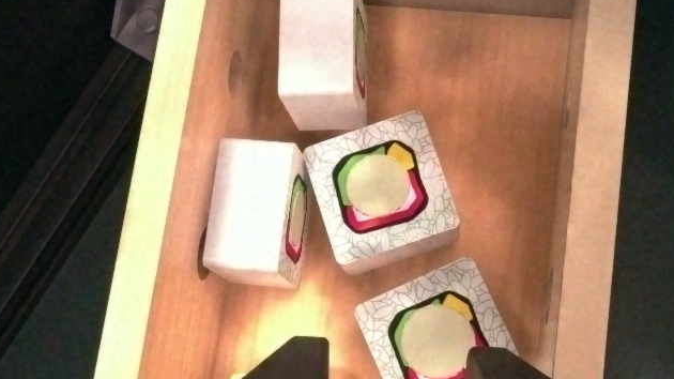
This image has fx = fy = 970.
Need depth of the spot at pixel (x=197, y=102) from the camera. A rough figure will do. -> 25 cm
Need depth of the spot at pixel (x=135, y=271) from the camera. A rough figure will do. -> 23 cm
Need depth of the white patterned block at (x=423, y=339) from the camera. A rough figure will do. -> 26 cm
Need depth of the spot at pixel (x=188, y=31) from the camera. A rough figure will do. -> 24 cm
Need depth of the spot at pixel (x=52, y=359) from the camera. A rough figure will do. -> 31 cm
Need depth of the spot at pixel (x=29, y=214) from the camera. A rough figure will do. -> 31 cm
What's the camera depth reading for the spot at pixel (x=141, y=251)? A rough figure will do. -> 23 cm
